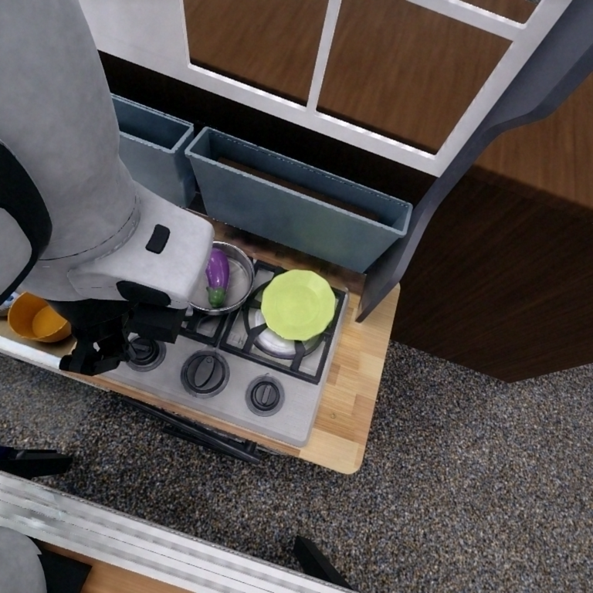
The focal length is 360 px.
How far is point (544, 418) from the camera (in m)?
1.076
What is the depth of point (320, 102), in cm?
47.4
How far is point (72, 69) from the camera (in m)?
0.136
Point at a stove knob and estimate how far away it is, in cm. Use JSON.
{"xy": [198, 375], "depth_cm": 42.3}
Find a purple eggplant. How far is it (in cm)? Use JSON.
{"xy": [219, 285], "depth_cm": 44.5}
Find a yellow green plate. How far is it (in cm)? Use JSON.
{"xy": [288, 311], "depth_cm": 46.9}
